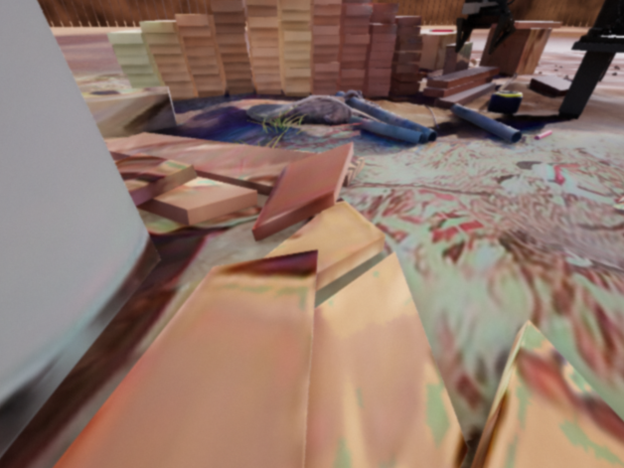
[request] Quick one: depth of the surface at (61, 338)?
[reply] Somewhere near 13.0 cm.
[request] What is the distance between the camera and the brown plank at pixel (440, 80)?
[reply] Looks like 76.9 cm.
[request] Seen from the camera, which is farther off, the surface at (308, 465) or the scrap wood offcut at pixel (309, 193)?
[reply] The scrap wood offcut at pixel (309, 193) is further away.
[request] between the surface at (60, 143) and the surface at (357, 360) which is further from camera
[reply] The surface at (357, 360) lies farther out.
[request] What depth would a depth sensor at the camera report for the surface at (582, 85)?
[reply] Depth: 62.2 cm.
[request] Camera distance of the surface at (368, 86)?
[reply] Its depth is about 80.3 cm.
